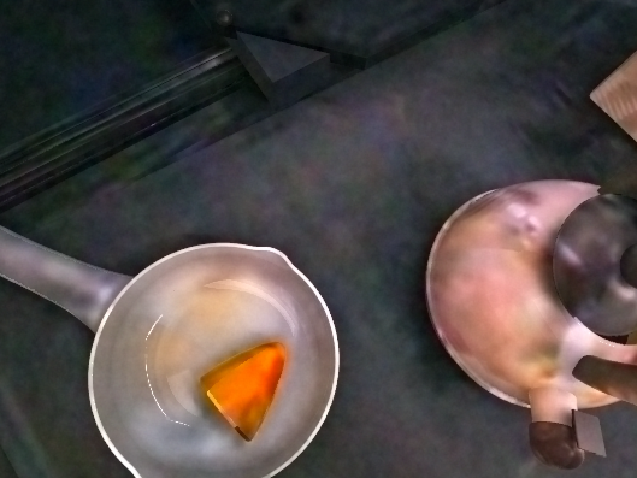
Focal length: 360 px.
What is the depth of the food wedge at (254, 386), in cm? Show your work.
Actual size ≈ 3.9 cm
Opposite edges: (220, 412), (285, 364)
Apparent size = √((285 − 220)² + (412 − 364)²) = 81 px
Depth = focal length × actual size ÷ apparent size = 360 × 3.9 ÷ 81 = 17.3 cm
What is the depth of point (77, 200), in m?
0.213
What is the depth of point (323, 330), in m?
0.194
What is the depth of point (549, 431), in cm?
14.7
